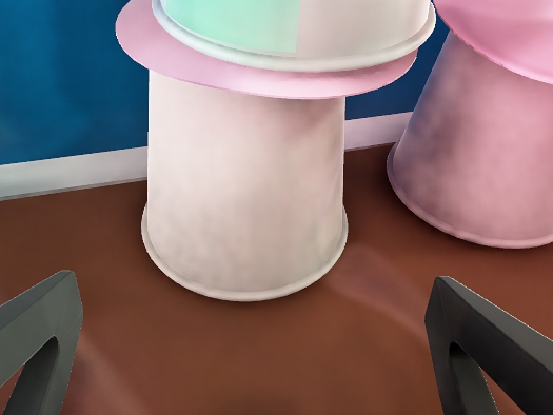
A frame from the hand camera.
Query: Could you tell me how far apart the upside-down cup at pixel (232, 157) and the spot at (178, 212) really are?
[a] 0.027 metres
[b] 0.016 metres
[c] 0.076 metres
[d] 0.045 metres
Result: [a]
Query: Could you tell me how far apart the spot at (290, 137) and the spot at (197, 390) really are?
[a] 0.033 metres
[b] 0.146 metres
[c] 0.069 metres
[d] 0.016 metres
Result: [c]
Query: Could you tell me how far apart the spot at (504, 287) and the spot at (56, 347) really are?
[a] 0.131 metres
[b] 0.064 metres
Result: [a]
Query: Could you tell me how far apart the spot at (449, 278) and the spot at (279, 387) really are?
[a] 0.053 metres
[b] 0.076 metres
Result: [a]
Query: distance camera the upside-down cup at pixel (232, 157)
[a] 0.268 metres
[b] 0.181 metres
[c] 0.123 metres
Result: [c]
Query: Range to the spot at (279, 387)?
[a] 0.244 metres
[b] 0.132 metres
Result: [b]
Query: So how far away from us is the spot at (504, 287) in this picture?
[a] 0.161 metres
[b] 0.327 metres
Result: [a]
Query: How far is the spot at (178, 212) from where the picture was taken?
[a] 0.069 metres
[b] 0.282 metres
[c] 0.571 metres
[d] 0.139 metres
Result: [d]
